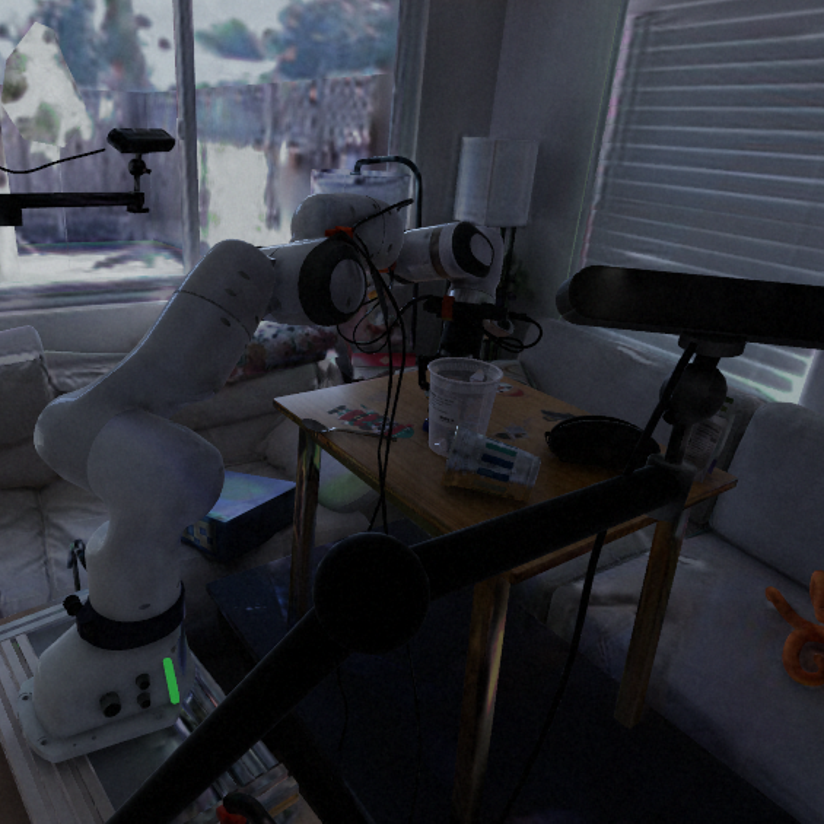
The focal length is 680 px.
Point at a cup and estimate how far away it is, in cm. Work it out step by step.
Pixel: (479, 460)
Edge pixels: (449, 453), (536, 480)
Span in the image = √((536 − 449)² + (480 − 453)²) = 91 px
True span ≈ 12.3 cm
Depth = focal length × true span / span in the image = 680 × 12.3 / 91 = 91.9 cm
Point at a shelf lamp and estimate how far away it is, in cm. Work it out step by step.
Pixel: (502, 185)
Edge pixels: (455, 200), (529, 209)
Span in the image = √((529 − 455)² + (209 − 200)²) = 75 px
True span ≈ 29.7 cm
Depth = focal length × true span / span in the image = 680 × 29.7 / 75 = 269.3 cm
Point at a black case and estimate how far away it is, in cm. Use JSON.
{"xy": [591, 447], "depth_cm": 104.5}
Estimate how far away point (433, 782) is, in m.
1.15
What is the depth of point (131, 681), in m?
0.82
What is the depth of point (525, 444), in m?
1.14
